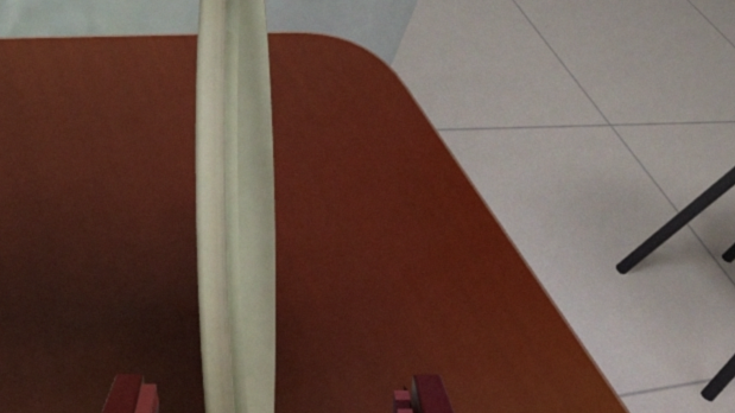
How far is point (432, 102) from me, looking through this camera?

178.2 cm.

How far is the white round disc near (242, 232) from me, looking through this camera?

17.5 cm.

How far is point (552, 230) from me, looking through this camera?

161.9 cm.

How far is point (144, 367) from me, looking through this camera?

32.5 cm.

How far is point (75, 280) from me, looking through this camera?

34.0 cm.

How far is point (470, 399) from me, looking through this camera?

36.3 cm.

